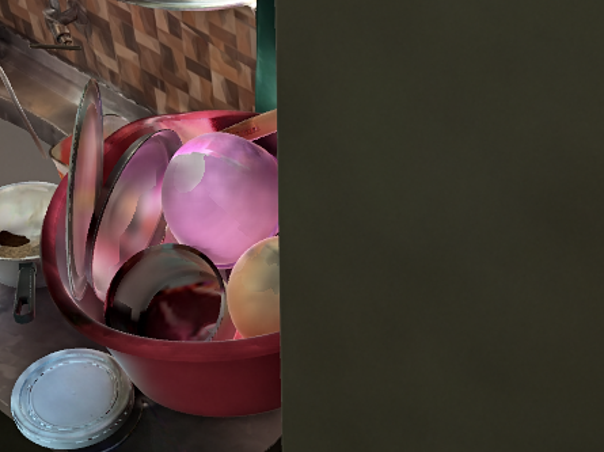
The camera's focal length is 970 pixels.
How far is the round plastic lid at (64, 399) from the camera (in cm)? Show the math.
Physical size ≈ 15.7 cm
Edge pixels: (10, 399), (134, 399)
Size in the image = 134 - 10 = 124 px
Distance = focal length * physical size / size in the image = 970 * 15.7 / 124 = 122.8 cm
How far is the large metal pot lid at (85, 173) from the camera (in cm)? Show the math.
Physical size ≈ 26.5 cm
Edge pixels: (75, 298), (93, 79)
Size in the image = sqrt((93 - 75)^2 + (298 - 79)^2) = 220 px
Distance = focal length * physical size / size in the image = 970 * 26.5 / 220 = 116.8 cm
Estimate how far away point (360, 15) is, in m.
0.651
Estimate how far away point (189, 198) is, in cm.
125.0
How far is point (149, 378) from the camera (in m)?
1.220
